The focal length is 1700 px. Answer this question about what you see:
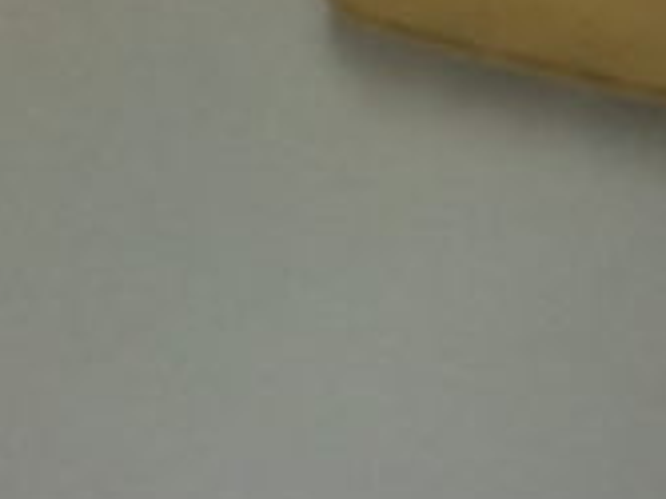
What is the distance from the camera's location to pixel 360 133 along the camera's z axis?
709 millimetres

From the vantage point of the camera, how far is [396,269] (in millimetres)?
689

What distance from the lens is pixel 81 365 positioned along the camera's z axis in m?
0.692

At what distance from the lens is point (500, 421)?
0.665 m

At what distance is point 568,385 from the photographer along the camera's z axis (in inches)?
26.23

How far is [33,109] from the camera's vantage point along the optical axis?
2.393 feet

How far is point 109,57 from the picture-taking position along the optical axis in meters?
0.733

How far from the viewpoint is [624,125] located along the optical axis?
696 millimetres
